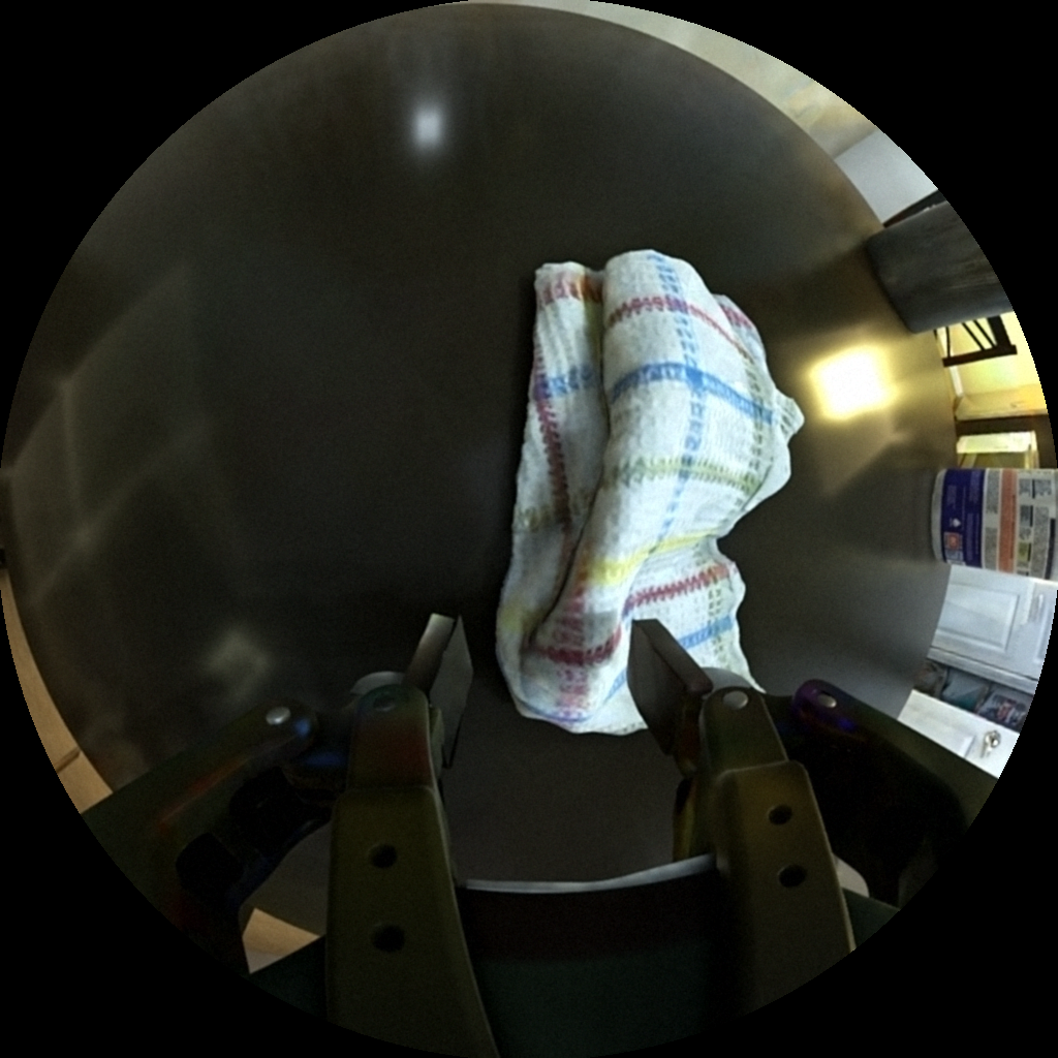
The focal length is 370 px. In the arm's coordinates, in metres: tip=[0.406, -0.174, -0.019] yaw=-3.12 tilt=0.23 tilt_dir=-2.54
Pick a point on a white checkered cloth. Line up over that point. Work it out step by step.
White checkered cloth: pixel (621, 429)
Going straight down, the gripper lands at: (544, 633)
Offset right in the picture: about 0.019 m
Offset up in the picture: about 0.062 m
Picture right, in the arm's axes = (cos(yaw), sin(yaw)) = (cos(-3.12), sin(-3.12)) = (-1.000, -0.022)
Picture up, in the arm's axes = (-sin(yaw), cos(yaw)) = (0.022, -1.000)
Move = offset right * picture right + offset up * picture up = 0.019 * (-1.000, -0.022) + 0.062 * (0.022, -1.000) = (-0.018, -0.062) m
Target = tip + move = (0.406, -0.174) + (-0.018, -0.062) = (0.388, -0.236) m
Length of the move = sqrt((-0.018)^2 + (-0.062)^2) = 0.065 m
Already lined up (within 0.02 m)? 0.065 >= 0.02, so no
